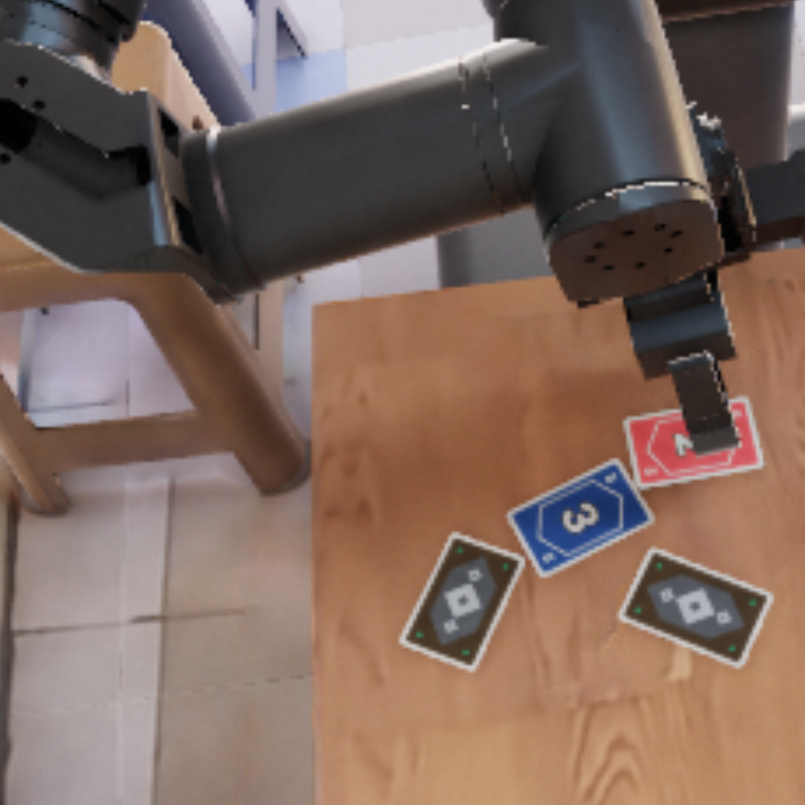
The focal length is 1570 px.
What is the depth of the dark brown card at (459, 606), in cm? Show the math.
Real size ≈ 8.1 cm
Edge pixels: (436, 657), (487, 546)
Size in the image = √((487 - 436)² + (657 - 546)²) = 122 px
Depth = focal length · real size / size in the image = 1570 · 8.1 / 122 = 104.2 cm
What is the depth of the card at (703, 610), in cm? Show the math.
Real size ≈ 8.3 cm
Edge pixels: (633, 582), (758, 632)
Size in the image = √((758 - 633)² + (632 - 582)²) = 135 px
Depth = focal length · real size / size in the image = 1570 · 8.3 / 135 = 96.5 cm
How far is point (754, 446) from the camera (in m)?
1.028
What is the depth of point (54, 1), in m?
0.747
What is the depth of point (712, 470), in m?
1.025
